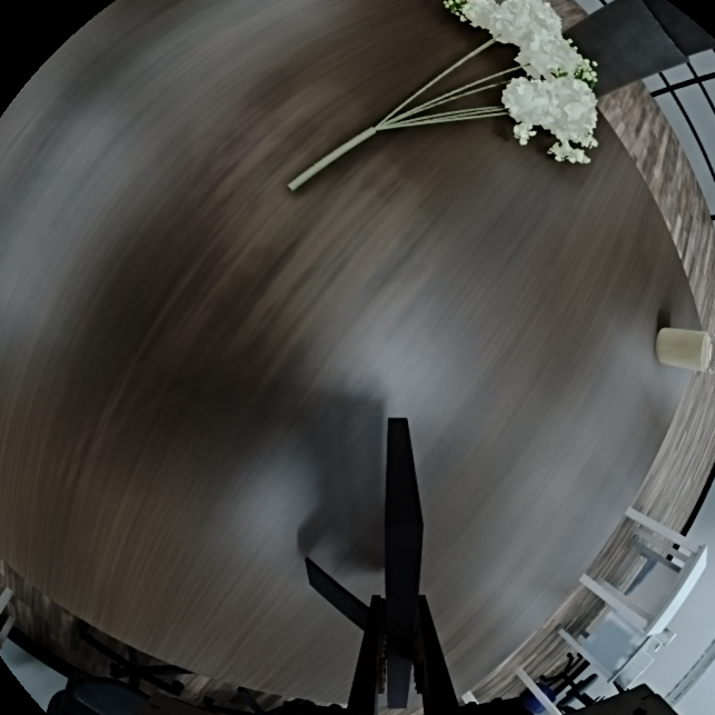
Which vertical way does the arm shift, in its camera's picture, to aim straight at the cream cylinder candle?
up
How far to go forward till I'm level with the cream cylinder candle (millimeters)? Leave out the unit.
155
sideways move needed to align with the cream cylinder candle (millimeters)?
right 364
